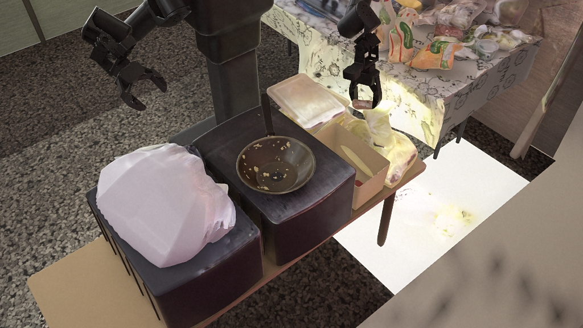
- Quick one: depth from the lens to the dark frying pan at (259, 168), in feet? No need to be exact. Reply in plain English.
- 5 feet.
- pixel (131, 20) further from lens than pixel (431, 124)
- no
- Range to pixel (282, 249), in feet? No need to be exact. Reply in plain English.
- Roughly 5 feet.
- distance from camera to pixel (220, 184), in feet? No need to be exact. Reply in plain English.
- Roughly 5 feet.
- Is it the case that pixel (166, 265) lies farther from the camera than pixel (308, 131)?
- no
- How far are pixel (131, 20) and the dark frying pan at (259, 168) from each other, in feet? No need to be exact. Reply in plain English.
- Straight line: 2 feet.
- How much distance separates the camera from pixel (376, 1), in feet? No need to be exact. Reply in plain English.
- Approximately 7 feet.
